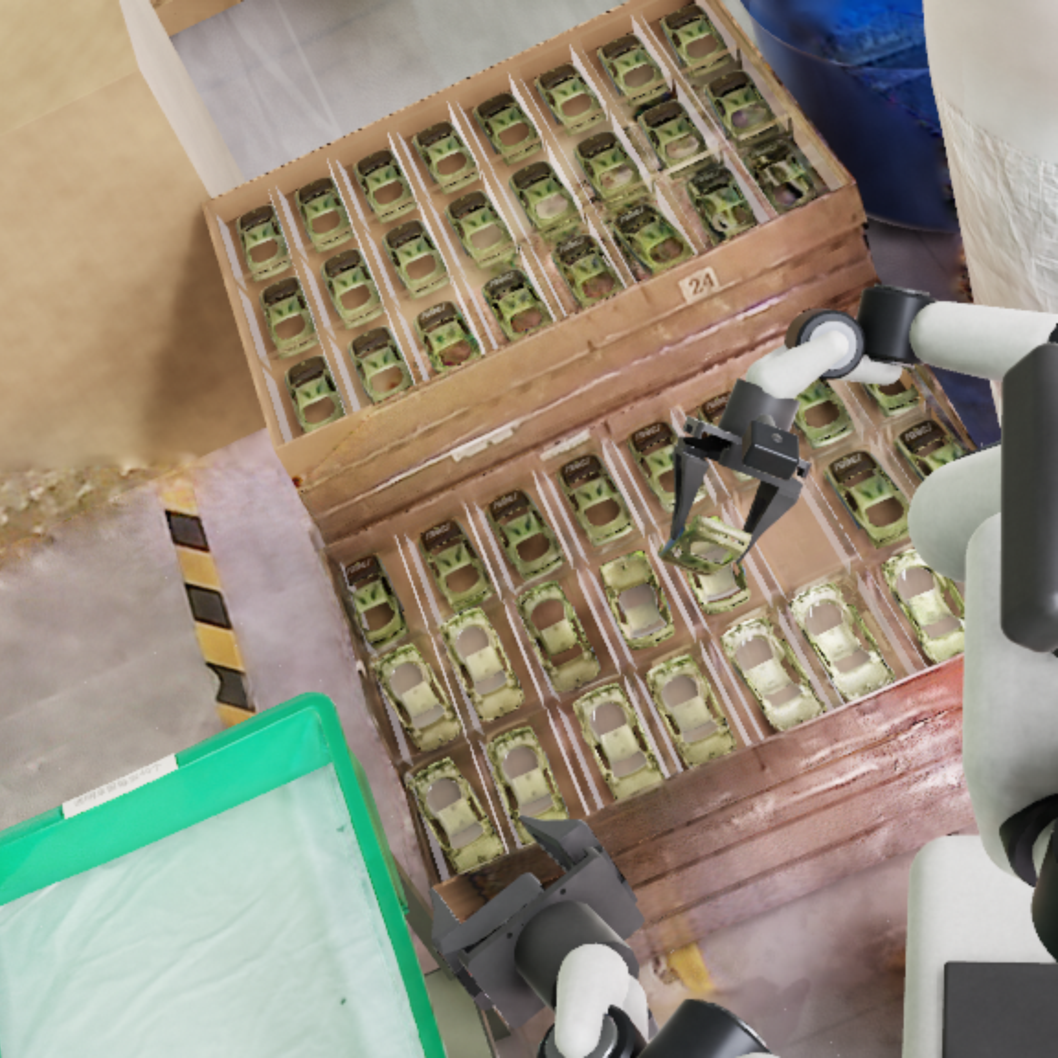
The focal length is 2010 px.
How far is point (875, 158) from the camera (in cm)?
240.3
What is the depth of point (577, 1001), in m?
1.078
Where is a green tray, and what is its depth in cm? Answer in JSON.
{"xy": [263, 750], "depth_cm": 162.7}
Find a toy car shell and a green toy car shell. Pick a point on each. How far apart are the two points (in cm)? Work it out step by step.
Toy car shell: at (443, 331), depth ~ 213.0 cm
Green toy car shell: at (634, 575), depth ~ 203.7 cm
Difference in the image plane ~ 31.9 cm
Depth difference = 213.0 - 203.7 = 9.3 cm
Total distance = sqrt(difference in the image plane**2 + depth difference**2) = sqrt(31.9**2 + 9.3**2) = 33.2 cm
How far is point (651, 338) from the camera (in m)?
2.098
